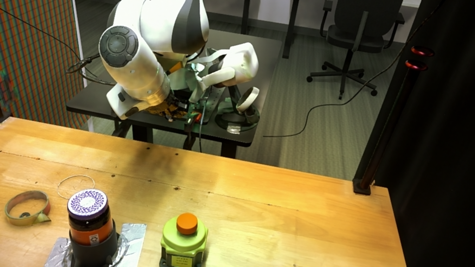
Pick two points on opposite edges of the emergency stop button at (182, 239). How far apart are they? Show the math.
True span: about 8.3 cm
Edge pixels: (161, 239), (205, 241)
Span in pixels = sqrt((205 - 161)^2 + (241 - 239)^2) = 44 px
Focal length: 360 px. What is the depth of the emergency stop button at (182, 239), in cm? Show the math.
Depth = focal length * true span / span in pixels = 360 * 8.3 / 44 = 67.9 cm
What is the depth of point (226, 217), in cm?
81.3
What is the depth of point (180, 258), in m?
0.672
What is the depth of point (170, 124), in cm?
111.1
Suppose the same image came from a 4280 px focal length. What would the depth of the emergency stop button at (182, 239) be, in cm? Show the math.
Depth = focal length * true span / span in pixels = 4280 * 8.3 / 44 = 807.4 cm
